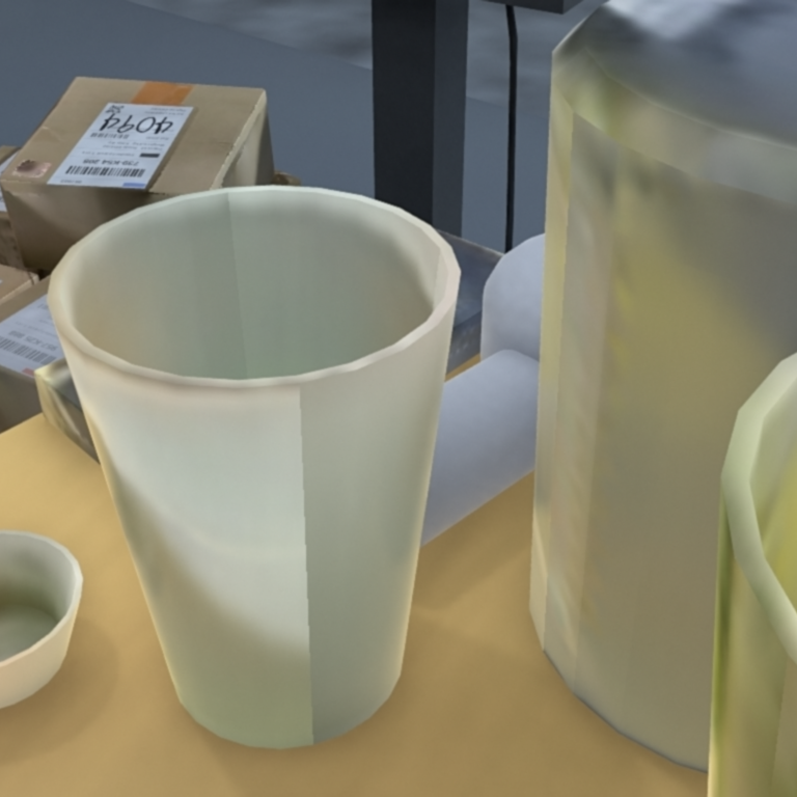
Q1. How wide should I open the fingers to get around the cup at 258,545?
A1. 6.1 cm.

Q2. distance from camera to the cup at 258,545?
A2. 20.1 cm.

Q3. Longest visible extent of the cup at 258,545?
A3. 11.1 cm.

